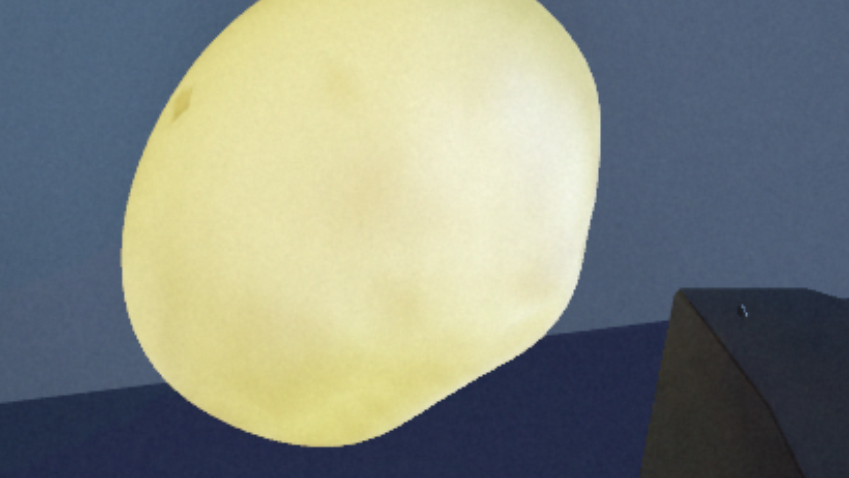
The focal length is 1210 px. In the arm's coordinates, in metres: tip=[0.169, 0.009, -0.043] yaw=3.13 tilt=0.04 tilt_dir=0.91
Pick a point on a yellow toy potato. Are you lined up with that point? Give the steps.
Yellow toy potato: at (276, 230)
Going straight down, the gripper lands at: (319, 321)
Gap right in the image ≈ -0.003 m
Gap up in the image ≈ 0.007 m
Image right, in the arm's axes = (cos(yaw), sin(yaw)) = (cos(3.13), sin(3.13)) = (-1.000, 0.012)
Image up, in the arm's axes = (-sin(yaw), cos(yaw)) = (-0.012, -1.000)
Move = gap right × image right + gap up × image up = -0.003 × (-1.000, 0.012) + 0.007 × (-0.012, -1.000) = (0.003, -0.007) m
Goal = tip + move = (0.169, 0.009) + (0.003, -0.007) = (0.172, 0.002) m
Distance to move = √(0.003² + (-0.007)²) = 0.008 m
Lined up (within 0.02 m)? 0.008 < 0.02, so yes
